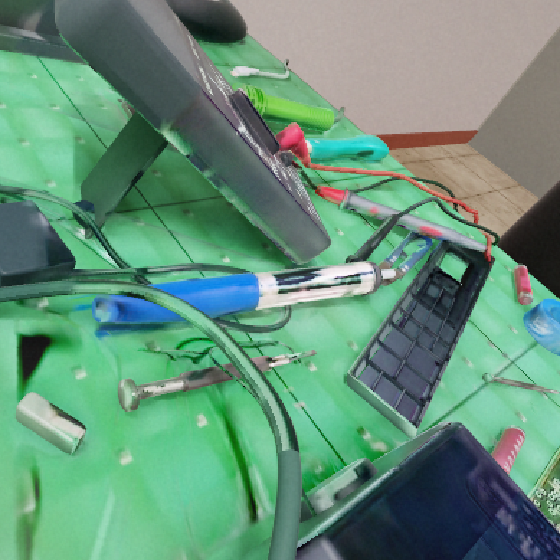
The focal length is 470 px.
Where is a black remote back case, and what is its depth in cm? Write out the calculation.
Pixel: (445, 314)
Endpoints: (385, 316), (454, 348)
Apparent span = √((454 − 385)² + (348 − 316)²) = 76 px
Actual span ≈ 4.6 cm
Depth = focal length × actual span / apparent span = 470 × 4.6 / 76 = 28.4 cm
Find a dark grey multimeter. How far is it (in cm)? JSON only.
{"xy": [233, 150], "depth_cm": 20.8}
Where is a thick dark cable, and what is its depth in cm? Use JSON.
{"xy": [285, 550], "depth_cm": 10.7}
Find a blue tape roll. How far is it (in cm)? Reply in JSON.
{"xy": [549, 328], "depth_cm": 31.9}
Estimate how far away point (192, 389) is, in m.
0.199
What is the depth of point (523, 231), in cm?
46.6
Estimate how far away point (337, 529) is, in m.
0.113
